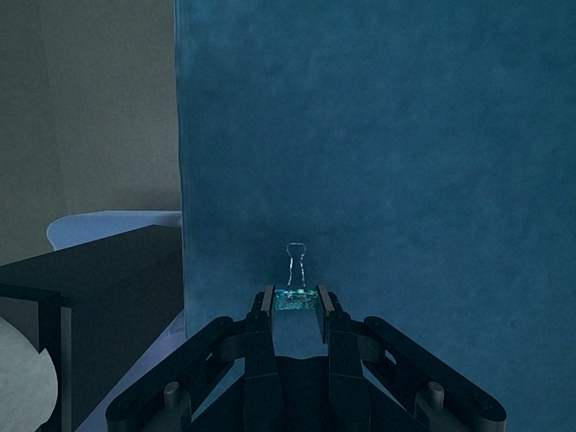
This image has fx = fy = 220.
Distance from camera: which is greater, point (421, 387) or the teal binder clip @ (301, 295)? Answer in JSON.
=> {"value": "teal binder clip @ (301, 295)"}
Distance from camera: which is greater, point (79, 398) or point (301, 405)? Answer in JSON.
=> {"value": "point (79, 398)"}
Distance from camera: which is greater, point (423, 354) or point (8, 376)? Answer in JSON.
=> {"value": "point (8, 376)"}
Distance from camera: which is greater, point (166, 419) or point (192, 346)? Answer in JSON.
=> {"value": "point (192, 346)"}
